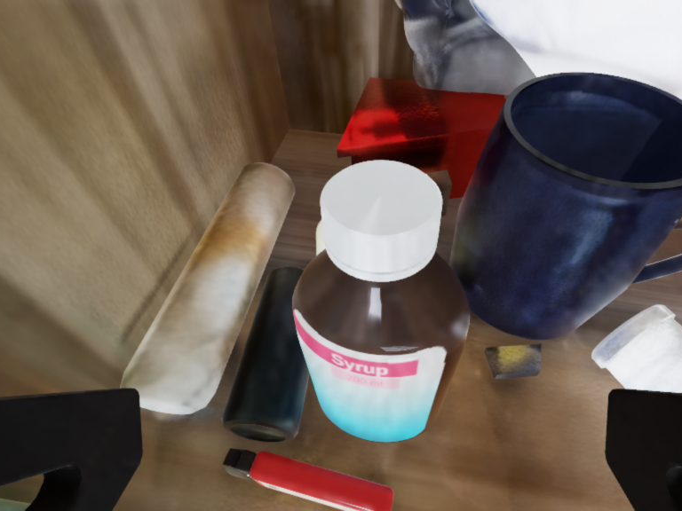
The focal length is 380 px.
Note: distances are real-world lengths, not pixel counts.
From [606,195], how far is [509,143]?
4.2 centimetres

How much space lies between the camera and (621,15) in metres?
0.165

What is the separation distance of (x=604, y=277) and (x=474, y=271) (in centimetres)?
6.2

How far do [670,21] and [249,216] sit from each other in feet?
0.777

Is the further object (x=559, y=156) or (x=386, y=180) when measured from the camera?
(x=559, y=156)

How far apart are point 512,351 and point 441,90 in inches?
8.09

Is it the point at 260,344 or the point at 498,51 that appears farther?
the point at 498,51

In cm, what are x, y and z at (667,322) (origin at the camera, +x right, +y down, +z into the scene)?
(16.0, 3.3, 17.2)

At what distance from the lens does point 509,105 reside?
0.162 m

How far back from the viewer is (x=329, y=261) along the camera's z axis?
11.7cm

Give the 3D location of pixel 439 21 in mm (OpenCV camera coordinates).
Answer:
(68, -161, 256)

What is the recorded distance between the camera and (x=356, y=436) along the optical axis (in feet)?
0.614

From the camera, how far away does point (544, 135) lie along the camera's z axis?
0.198 metres

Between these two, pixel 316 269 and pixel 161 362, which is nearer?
pixel 316 269

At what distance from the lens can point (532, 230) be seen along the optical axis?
0.154 m

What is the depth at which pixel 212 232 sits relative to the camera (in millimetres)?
238

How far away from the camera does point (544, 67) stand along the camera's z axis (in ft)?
0.708
